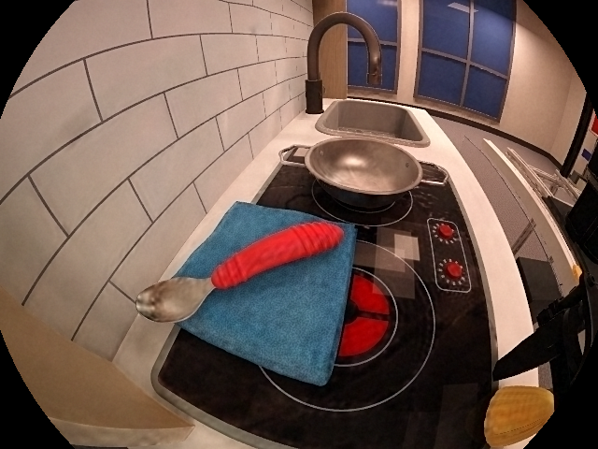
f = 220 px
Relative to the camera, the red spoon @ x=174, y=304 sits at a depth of 4.1 inches.
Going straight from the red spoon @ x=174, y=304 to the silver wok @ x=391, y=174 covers 7.9 inches.
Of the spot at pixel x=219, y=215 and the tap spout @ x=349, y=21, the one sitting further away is the tap spout @ x=349, y=21.
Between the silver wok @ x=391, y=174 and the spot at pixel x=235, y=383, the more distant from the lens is the silver wok @ x=391, y=174.
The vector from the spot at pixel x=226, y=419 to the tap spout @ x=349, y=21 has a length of 16.8 inches.
